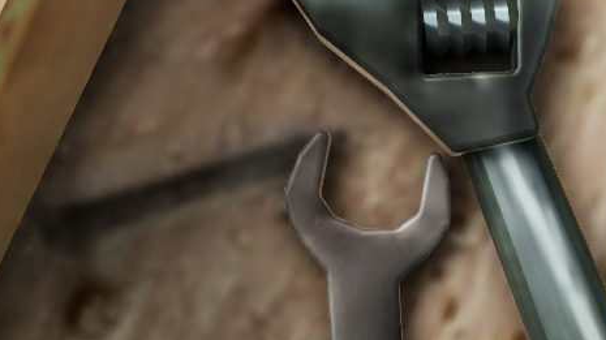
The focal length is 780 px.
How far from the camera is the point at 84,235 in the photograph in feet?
0.600

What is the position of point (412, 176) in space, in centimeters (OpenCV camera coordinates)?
(2.5, 0.1, 17.5)

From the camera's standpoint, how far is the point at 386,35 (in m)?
0.166

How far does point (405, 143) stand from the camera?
0.175 m

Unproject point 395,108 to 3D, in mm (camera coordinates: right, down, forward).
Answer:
(21, -14, 176)

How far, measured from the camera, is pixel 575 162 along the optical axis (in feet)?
0.558

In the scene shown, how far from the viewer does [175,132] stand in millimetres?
182

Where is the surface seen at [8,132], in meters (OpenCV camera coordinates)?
(-0.049, -0.006, 0.140)

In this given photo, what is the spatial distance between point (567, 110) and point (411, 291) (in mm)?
54

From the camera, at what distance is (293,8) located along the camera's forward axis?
18.0 cm

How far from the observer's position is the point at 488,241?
17.1 centimetres

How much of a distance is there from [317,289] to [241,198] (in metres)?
0.027

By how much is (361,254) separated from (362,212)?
0.012 metres

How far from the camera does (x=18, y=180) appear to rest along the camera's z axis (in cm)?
15.0

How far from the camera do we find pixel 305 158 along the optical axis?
0.559 ft
